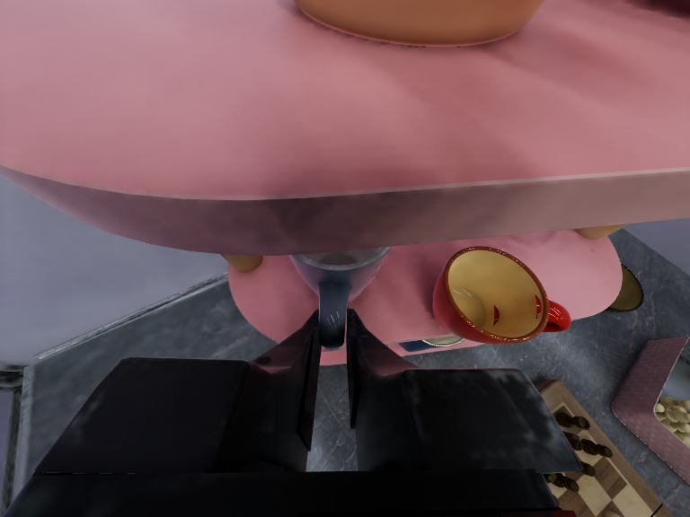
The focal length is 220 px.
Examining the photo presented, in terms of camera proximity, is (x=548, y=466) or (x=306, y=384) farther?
(x=306, y=384)

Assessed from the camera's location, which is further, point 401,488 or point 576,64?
point 576,64

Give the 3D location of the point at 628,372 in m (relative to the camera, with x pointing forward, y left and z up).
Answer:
(0.354, -0.456, -0.183)

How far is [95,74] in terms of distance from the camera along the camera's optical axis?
42 millimetres

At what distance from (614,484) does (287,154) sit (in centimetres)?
50.3

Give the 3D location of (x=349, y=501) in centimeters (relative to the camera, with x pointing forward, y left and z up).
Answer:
(2.3, 0.0, -2.5)

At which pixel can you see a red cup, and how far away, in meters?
(504, 289), 0.169 meters

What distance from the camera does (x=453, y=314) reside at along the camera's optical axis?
0.140 meters

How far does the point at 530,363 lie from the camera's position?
1.166 feet

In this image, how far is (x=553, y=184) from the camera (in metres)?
0.033

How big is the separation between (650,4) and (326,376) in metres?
0.400

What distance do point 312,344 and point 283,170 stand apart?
0.264ft

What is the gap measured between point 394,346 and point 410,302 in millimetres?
168

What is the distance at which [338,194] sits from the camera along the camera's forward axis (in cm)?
3.0

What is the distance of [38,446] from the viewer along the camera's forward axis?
0.944ft

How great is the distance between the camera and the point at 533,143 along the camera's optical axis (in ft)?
0.119

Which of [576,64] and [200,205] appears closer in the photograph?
[200,205]

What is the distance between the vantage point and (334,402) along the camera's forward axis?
321 millimetres
